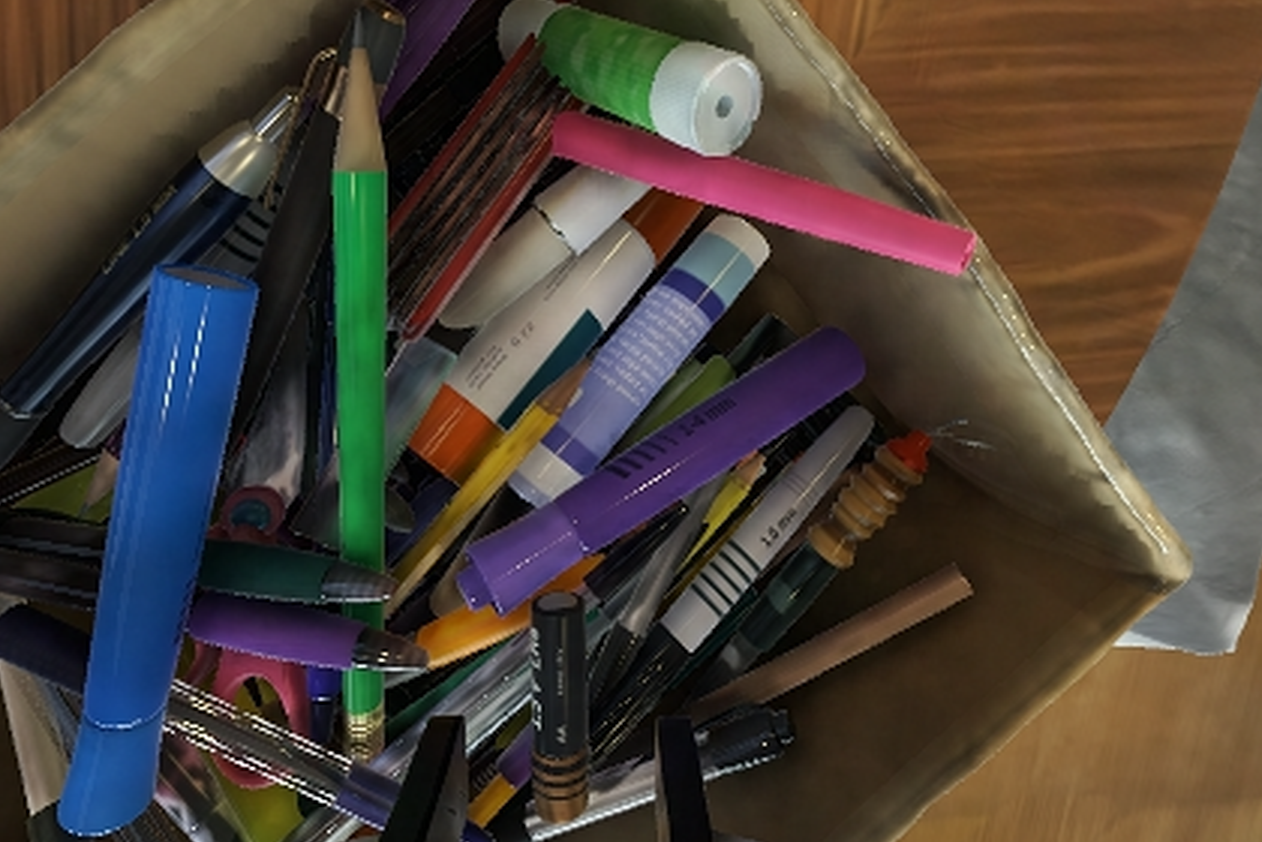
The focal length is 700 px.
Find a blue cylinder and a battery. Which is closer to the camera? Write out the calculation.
Blue cylinder: at (211, 317), depth ≈ 12.8 cm
Battery: at (560, 759), depth ≈ 16.0 cm
Depths: 12.8 < 16.0
Closer to the camera: blue cylinder
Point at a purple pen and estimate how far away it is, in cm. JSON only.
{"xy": [256, 636], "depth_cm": 15.1}
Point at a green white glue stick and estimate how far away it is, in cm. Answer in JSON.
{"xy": [587, 64], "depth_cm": 14.8}
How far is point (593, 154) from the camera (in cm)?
15.4
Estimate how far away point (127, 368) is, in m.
0.147
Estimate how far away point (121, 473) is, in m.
0.132
